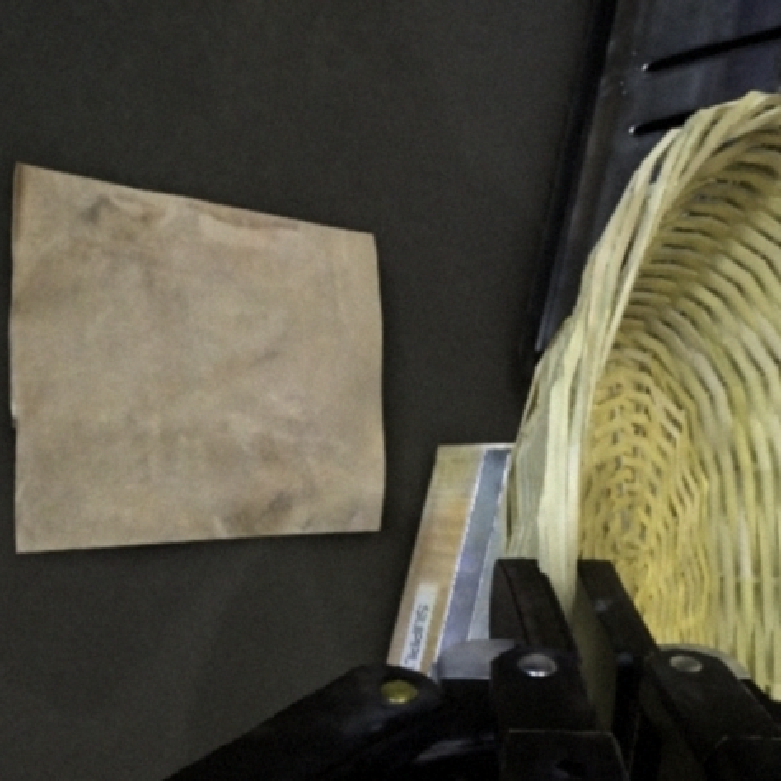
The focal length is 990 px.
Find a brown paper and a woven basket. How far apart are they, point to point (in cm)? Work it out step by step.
Brown paper: at (167, 425), depth ≈ 36.1 cm
Woven basket: at (752, 498), depth ≈ 26.6 cm
Offset across the image ≈ 17.8 cm
Depth offset = 36.1 − 26.6 = 9.5 cm
Total distance = √(offset across the image² + depth offset²) = √(17.8² + 9.5²) = 20.2 cm
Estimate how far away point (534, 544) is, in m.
0.19
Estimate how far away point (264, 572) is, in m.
0.40
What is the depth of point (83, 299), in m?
0.34
